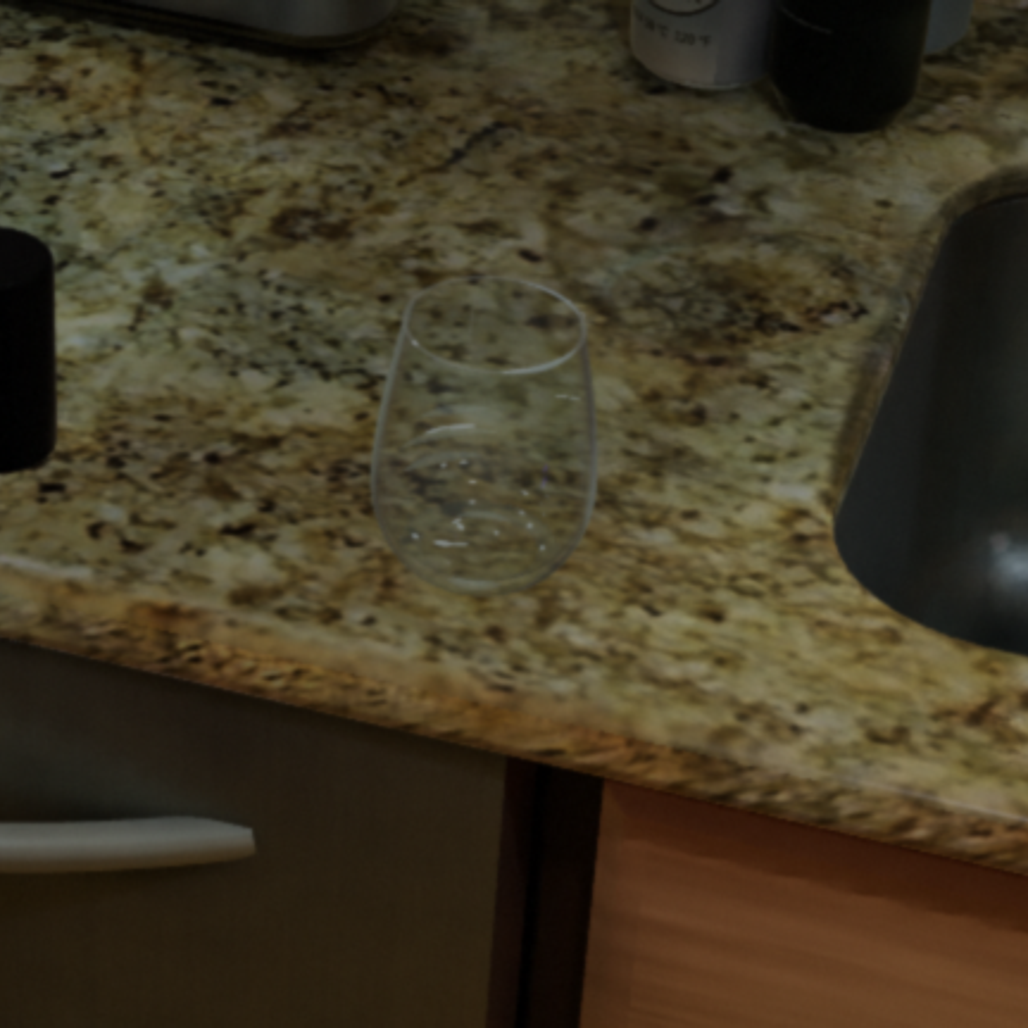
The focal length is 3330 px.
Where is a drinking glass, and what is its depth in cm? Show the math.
Location: (498, 496)
Endpoints: (484, 276), (484, 597)
Apparent span = 597 - 276 = 321 px
True span ≈ 11.8 cm
Depth = focal length * true span / apparent span = 3330 * 11.8 / 321 = 122.4 cm
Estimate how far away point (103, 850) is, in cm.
126.2
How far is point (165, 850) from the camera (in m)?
1.263
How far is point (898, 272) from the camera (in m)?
1.464
